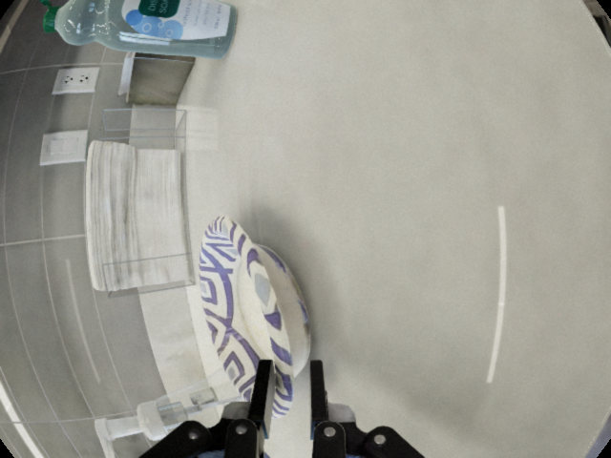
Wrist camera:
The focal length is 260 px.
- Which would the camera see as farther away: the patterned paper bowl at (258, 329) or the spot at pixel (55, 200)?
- The spot at pixel (55, 200) sits farther back.
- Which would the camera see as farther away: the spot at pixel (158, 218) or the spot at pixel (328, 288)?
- The spot at pixel (158, 218) sits farther back.
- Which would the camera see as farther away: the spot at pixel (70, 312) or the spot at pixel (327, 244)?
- The spot at pixel (70, 312) sits farther back.
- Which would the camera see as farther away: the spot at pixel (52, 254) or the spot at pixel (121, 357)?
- The spot at pixel (121, 357) sits farther back.
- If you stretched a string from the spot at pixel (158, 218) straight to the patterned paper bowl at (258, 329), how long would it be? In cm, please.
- 28.7 centimetres or so.
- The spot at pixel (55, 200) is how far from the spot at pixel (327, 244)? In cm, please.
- Close to 54.8 centimetres.
